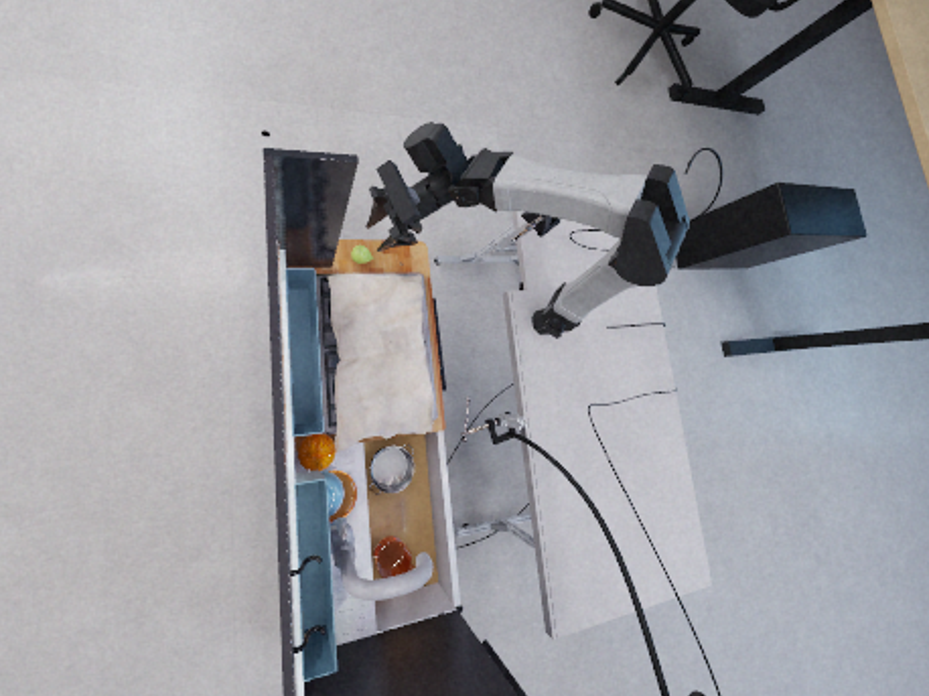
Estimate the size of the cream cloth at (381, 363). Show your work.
Actual size ~ 30.9 cm
Edge pixels: (377, 276), (385, 438)
Apparent size = sqrt((385 - 377)**2 + (438 - 276)**2) = 162 px
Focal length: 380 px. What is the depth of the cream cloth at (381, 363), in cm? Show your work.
Distance from the camera = focal length * actual size / apparent size = 380 * 30.9 / 162 = 72.5 cm
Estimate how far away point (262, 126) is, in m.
1.305
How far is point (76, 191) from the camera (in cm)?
111.5
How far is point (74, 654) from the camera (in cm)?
94.8
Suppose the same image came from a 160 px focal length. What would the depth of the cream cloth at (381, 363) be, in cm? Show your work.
Distance from the camera = focal length * actual size / apparent size = 160 * 30.9 / 162 = 30.5 cm
